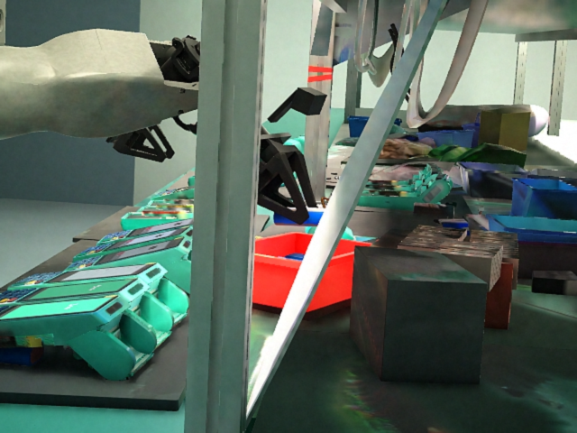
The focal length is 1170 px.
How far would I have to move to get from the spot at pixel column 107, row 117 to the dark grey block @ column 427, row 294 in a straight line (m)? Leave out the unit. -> 0.454
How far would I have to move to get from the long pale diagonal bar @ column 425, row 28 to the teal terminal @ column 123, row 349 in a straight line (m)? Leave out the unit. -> 0.368
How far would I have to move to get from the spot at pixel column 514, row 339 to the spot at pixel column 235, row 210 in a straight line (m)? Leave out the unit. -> 0.516
